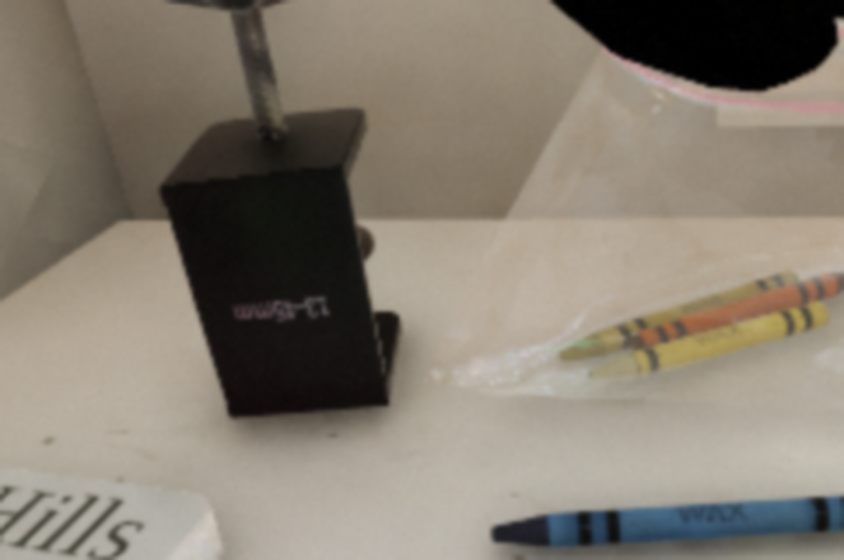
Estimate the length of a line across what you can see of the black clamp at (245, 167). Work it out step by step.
Actual size ≈ 5.0 cm
Endpoints: (161, 182), (360, 148)
Apparent size = √((360 - 161)² + (182 - 148)²) = 202 px
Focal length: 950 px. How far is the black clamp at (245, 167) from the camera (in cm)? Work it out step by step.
Distance = focal length · actual size / apparent size = 950 · 5.0 / 202 = 23.5 cm
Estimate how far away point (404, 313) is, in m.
0.324
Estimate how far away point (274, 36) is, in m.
0.382
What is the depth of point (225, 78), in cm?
39.7
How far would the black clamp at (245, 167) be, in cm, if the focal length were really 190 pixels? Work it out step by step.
Distance = focal length · actual size / apparent size = 190 · 5.0 / 202 = 4.7 cm
